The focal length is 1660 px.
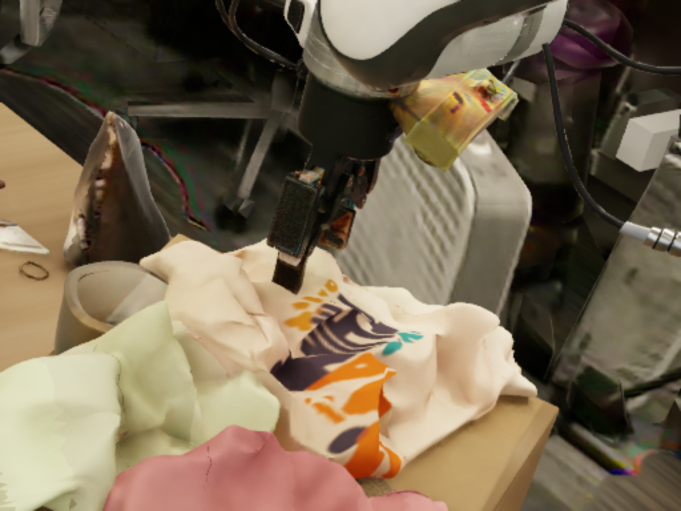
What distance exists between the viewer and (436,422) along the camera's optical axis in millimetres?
1217

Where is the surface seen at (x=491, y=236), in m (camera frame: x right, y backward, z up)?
(0.254, -2.787, 0.032)

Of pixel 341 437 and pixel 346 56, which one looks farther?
pixel 341 437

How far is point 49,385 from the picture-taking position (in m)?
1.03

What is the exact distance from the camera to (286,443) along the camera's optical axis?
44.49 inches

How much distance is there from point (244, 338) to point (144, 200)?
27.12 inches

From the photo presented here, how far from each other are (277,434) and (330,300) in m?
0.13

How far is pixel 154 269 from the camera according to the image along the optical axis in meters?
1.22

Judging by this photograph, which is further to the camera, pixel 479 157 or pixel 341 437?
pixel 479 157

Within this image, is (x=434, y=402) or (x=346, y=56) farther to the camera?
(x=434, y=402)

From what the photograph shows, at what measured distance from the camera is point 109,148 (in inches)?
67.68

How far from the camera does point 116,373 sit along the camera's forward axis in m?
1.06

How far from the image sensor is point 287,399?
1123 millimetres

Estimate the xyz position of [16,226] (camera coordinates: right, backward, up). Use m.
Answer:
(-0.362, -1.848, 0.032)

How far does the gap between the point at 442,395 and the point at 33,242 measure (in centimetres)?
72.4

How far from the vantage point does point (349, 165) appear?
48.28 inches

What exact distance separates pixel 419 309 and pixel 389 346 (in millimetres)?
110

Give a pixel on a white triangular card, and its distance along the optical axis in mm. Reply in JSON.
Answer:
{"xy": [8, 234], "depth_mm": 1829}
